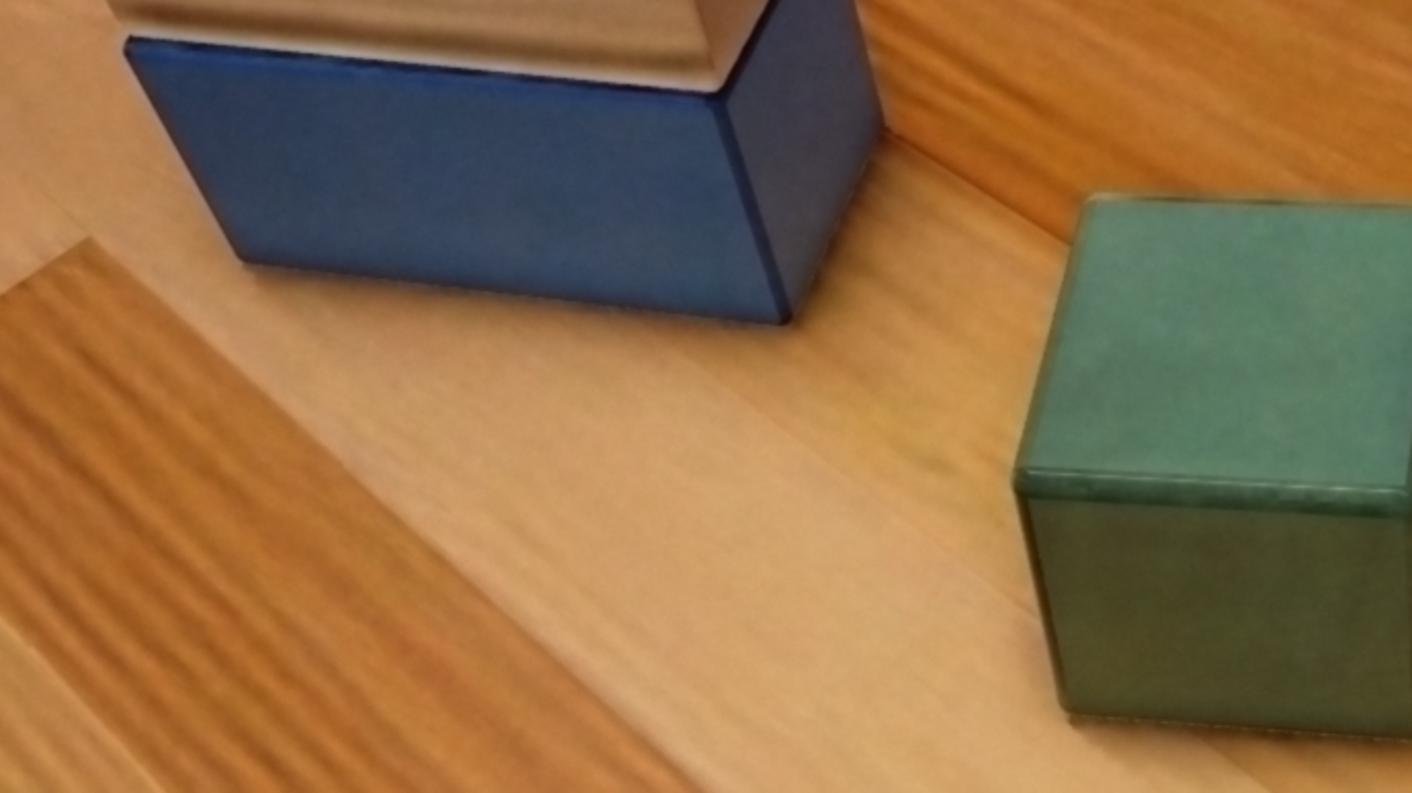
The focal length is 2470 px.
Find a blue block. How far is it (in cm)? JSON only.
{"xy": [578, 181], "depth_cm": 22.0}
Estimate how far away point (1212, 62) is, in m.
0.242
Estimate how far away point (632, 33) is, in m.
0.203
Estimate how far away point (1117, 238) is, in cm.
18.7
